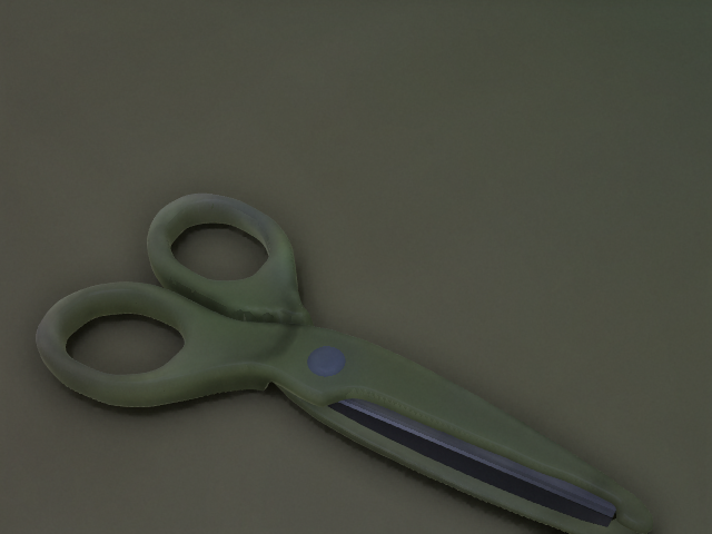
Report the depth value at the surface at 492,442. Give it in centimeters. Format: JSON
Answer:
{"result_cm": 19.9}
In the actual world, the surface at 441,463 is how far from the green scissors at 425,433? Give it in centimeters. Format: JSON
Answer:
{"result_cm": 0.7}
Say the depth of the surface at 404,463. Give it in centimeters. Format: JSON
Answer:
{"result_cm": 20.1}
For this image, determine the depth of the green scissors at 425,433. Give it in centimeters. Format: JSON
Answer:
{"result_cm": 20.3}
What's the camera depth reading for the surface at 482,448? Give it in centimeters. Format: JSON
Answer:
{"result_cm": 20.0}
